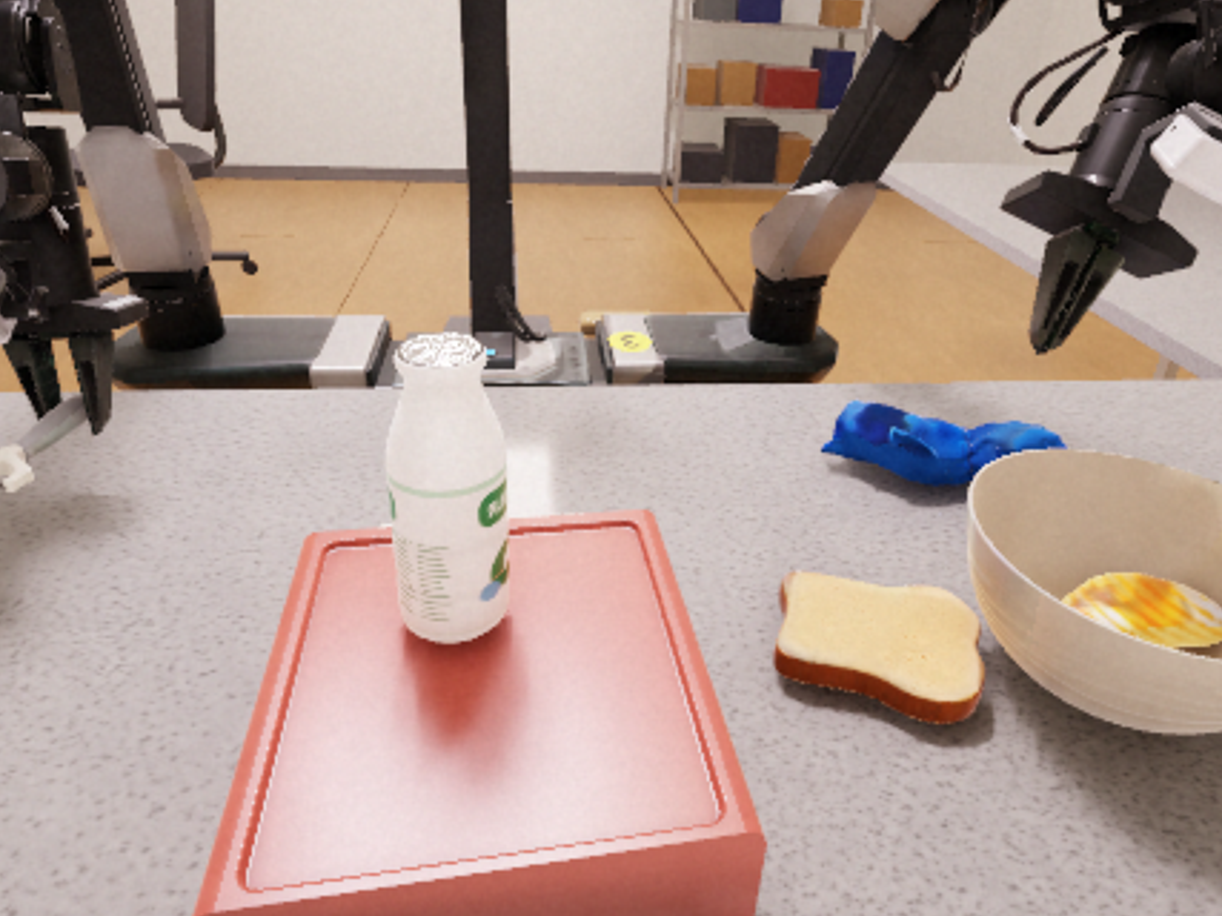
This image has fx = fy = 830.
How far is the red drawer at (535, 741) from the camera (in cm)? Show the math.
Physical span ≈ 19.2 cm
Endpoints: (226, 797), (720, 709)
Span in the image = √((720 - 226)² + (797 - 709)²) = 502 px
Distance from the camera = focal length × physical span / span in the image = 830 × 19.2 / 502 = 31.7 cm
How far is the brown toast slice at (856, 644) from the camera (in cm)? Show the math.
Physical span ≈ 11.3 cm
Endpoints: (779, 635), (981, 660)
Span in the image = √((981 - 779)² + (660 - 635)²) = 204 px
Distance from the camera = focal length × physical span / span in the image = 830 × 11.3 / 204 = 46.0 cm
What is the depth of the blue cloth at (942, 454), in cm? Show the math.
Physical span ≈ 4.8 cm
Endpoints: (939, 483), (947, 424)
Span in the image = √((947 - 939)² + (483 - 424)²) = 60 px
Distance from the camera = focal length × physical span / span in the image = 830 × 4.8 / 60 = 66.4 cm
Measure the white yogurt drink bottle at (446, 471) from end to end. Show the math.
Physical span ≈ 14.1 cm
Endpoints: (441, 332), (453, 643)
Span in the image = √((453 - 441)² + (643 - 332)²) = 311 px
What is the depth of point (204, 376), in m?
0.831
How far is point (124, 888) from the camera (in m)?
0.348
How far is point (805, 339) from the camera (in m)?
0.949
